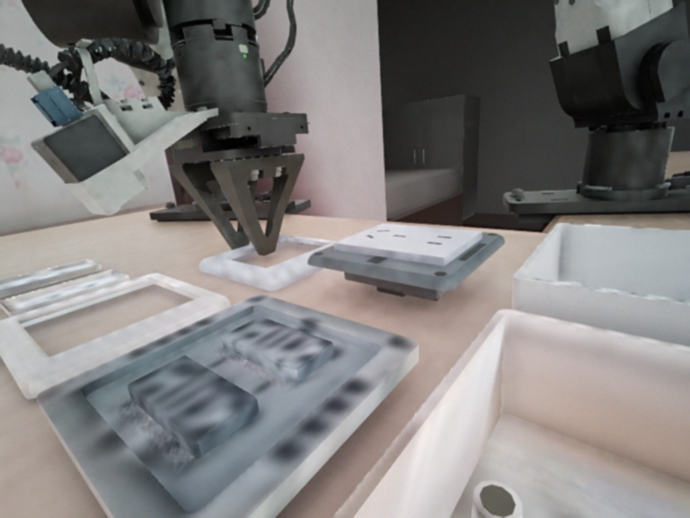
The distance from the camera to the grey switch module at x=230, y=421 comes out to 0.084 m.
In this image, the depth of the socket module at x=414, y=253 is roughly 0.161 m.
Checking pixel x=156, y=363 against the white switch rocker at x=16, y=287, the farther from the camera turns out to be the white switch rocker at x=16, y=287.
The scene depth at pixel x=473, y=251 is 0.169 m.
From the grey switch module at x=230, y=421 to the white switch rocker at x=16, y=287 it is 0.252 m.
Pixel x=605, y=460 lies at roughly 0.082 m from the camera.
